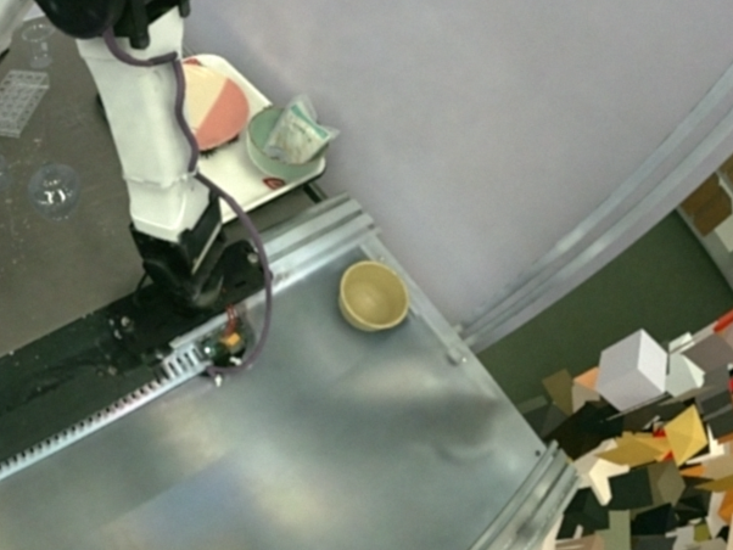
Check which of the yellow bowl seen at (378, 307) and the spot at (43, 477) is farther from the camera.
yellow bowl seen at (378, 307)
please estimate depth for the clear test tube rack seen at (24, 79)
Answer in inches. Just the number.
20.7
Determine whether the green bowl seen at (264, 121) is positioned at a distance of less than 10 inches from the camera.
No.
